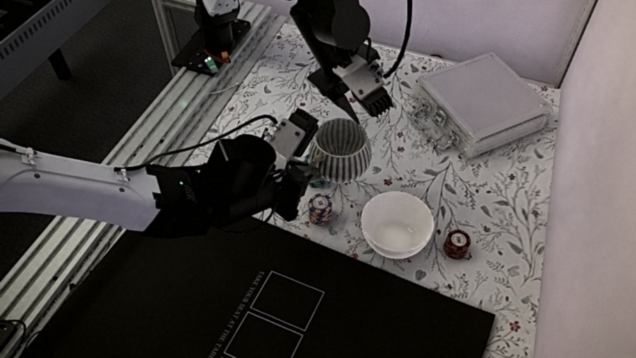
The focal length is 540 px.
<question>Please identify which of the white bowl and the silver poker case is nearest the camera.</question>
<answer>the white bowl</answer>
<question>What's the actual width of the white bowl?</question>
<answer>12.1 cm</answer>
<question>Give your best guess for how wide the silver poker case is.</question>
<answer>24.8 cm</answer>
